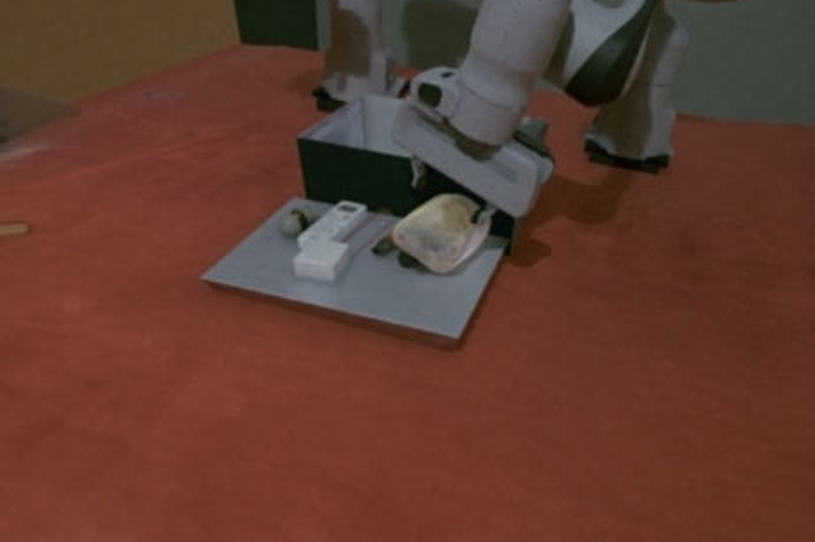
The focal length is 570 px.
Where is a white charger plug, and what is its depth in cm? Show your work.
Pixel: (326, 263)
Endpoints: (295, 256), (346, 263)
Span in the image = sqrt((346 - 295)**2 + (263 - 256)**2) = 51 px
True span ~ 6.5 cm
Distance from the camera = focal length * true span / span in the image = 570 * 6.5 / 51 = 72.6 cm
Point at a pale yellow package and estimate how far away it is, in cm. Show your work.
Pixel: (444, 216)
Endpoints: (419, 206), (468, 255)
Span in the image = sqrt((468 - 419)**2 + (255 - 206)**2) = 69 px
True span ~ 9.1 cm
Distance from the camera = focal length * true span / span in the image = 570 * 9.1 / 69 = 75.2 cm
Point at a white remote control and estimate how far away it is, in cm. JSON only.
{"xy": [326, 230], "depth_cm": 80.5}
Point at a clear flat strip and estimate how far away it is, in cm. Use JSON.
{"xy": [368, 226], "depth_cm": 79.8}
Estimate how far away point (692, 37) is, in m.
2.14
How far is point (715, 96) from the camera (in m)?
2.23
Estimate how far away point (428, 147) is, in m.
0.70
